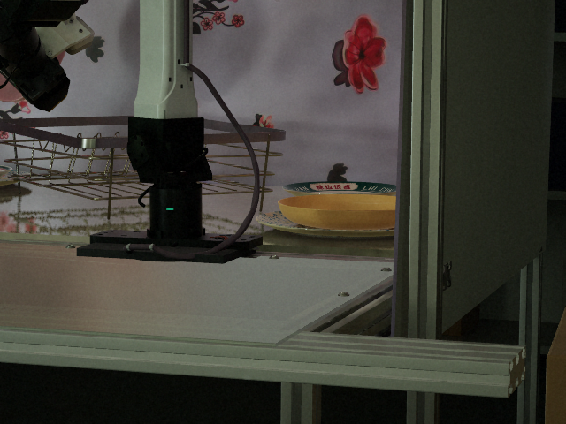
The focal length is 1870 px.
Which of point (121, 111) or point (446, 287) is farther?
point (121, 111)

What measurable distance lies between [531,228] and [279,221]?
17.85 inches

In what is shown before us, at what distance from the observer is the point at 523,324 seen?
9.460 feet

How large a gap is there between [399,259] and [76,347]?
0.389m

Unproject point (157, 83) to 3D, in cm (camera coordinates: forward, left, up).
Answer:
(219.2, 14.7, 15.1)

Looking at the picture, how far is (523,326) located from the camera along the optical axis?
288.4 cm

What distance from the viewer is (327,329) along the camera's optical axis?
5.650 ft

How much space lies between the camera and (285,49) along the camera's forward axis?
2.984 metres

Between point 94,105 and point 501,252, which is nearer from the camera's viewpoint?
point 501,252

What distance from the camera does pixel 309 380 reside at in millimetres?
1618

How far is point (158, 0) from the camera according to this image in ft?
7.160

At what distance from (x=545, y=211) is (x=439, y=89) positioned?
103.3 cm

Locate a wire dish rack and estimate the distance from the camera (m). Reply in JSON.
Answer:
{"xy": [17, 126], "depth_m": 2.734}

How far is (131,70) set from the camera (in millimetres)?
3064

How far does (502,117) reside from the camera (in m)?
2.454

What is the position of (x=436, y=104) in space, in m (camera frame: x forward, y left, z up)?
(1.881, -0.154, 0.108)

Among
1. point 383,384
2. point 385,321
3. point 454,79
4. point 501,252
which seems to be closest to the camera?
point 383,384

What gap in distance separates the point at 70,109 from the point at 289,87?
383mm
